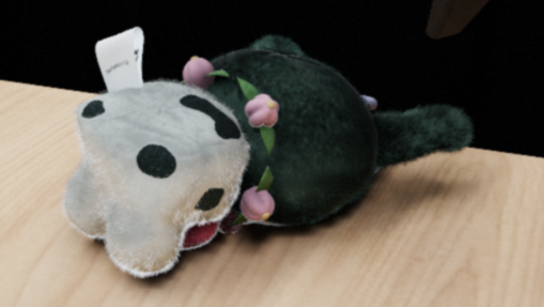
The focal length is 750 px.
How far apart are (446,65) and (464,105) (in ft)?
0.239

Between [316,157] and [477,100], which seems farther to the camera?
[477,100]

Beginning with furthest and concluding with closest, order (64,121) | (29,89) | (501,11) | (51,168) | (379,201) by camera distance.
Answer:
(501,11)
(29,89)
(64,121)
(51,168)
(379,201)

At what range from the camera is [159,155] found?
0.640 ft

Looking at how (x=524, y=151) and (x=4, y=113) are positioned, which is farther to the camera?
(x=524, y=151)

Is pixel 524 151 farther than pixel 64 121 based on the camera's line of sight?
Yes

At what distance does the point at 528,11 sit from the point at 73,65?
935mm

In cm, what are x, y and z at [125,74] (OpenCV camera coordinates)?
(-4.2, -2.3, 21.4)

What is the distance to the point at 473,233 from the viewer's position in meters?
0.237

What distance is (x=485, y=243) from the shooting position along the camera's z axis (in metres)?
0.232

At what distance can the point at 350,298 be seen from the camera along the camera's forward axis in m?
0.208

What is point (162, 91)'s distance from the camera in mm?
215

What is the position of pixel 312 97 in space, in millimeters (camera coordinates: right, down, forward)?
(12, -17, 227)

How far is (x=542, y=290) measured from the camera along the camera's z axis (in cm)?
21.0

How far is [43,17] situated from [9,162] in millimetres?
1390

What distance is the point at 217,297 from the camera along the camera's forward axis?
20.9 centimetres

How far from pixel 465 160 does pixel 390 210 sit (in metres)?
0.049

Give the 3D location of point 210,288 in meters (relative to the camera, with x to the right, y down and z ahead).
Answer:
(-0.018, 0.038, 0.213)

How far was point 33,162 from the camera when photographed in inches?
11.35

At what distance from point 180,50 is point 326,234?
1.238 meters

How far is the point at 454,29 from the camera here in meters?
0.207

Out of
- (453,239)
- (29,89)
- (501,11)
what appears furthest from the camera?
(501,11)

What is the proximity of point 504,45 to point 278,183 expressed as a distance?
107.4 centimetres
